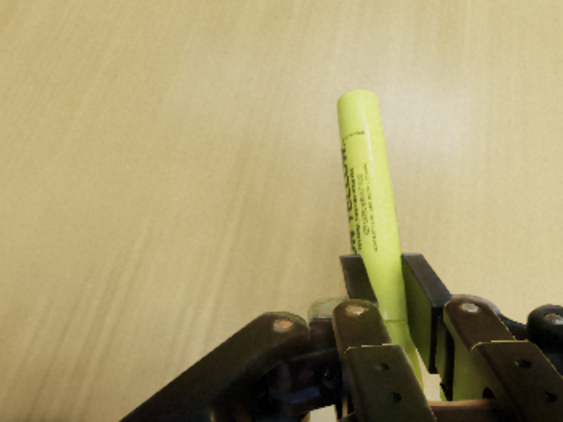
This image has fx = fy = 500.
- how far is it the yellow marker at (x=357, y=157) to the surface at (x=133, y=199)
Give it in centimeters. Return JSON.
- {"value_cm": 11.7}
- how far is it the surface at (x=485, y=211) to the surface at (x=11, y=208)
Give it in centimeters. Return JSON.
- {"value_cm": 22.7}
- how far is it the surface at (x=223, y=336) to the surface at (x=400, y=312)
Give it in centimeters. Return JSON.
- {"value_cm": 8.8}
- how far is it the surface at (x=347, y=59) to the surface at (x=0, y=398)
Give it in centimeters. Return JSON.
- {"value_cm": 23.0}
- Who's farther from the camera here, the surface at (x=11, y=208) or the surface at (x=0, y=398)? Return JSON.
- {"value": "surface at (x=11, y=208)"}
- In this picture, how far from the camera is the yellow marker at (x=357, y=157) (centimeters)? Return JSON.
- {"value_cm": 18.2}
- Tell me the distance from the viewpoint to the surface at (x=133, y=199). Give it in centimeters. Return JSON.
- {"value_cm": 24.2}
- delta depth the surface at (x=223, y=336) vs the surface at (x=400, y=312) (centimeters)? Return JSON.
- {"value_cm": 5.8}
